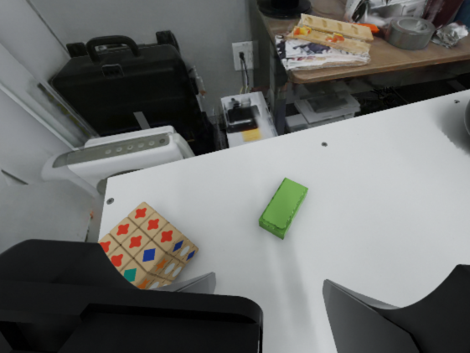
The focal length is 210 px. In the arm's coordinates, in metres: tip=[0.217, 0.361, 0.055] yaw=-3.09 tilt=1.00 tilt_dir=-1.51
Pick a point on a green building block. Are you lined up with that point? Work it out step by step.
Green building block: pixel (282, 211)
Where the gripper would land if lowered straight down: (269, 291)
Gap right in the image ≈ 0.012 m
Gap up in the image ≈ 0.072 m
Image right, in the arm's axes = (cos(yaw), sin(yaw)) = (cos(-3.09), sin(-3.09)) = (-0.999, -0.052)
Image up, in the arm's axes = (-sin(yaw), cos(yaw)) = (0.052, -0.999)
Move = gap right × image right + gap up × image up = 0.012 × (-0.999, -0.052) + 0.072 × (0.052, -0.999) = (-0.008, -0.073) m
Target = tip + move = (0.217, 0.361) + (-0.008, -0.073) = (0.209, 0.288) m
Length of the move = √((-0.008)² + (-0.073)²) = 0.073 m
Lined up (within 0.02 m)? 0.073 ≥ 0.02, so no
